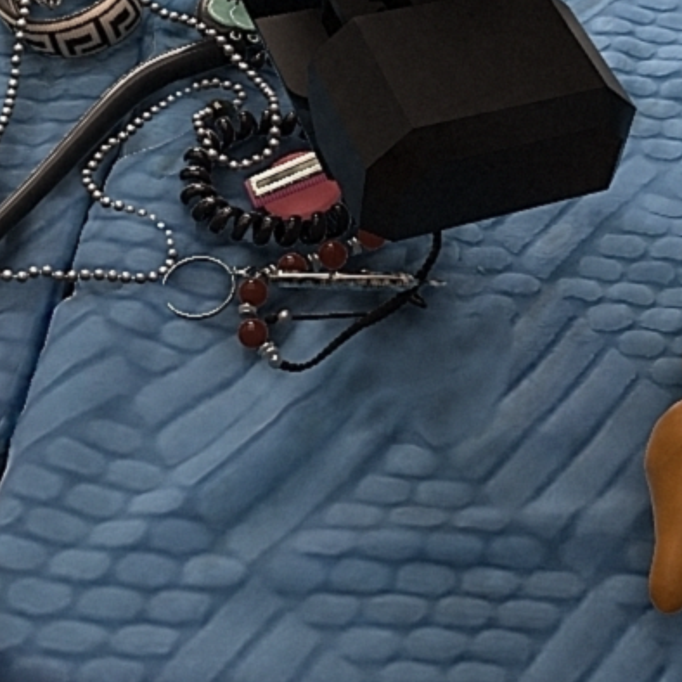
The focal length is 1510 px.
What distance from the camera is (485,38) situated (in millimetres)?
309

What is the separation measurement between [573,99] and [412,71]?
0.033 meters

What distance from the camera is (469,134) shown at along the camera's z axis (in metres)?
0.296

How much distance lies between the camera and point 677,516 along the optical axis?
356 millimetres

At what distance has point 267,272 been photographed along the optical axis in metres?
0.408

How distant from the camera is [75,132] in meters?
0.436

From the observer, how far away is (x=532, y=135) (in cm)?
30.0

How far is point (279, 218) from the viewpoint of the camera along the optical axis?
16.43 inches

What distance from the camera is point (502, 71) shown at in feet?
0.997

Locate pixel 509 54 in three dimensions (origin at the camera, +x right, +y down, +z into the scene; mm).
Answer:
(35, -59, 307)

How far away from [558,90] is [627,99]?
0.019 meters

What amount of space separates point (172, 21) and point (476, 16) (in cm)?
17.1

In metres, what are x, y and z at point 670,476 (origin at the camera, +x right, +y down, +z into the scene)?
(0.079, 0.033, 0.362)

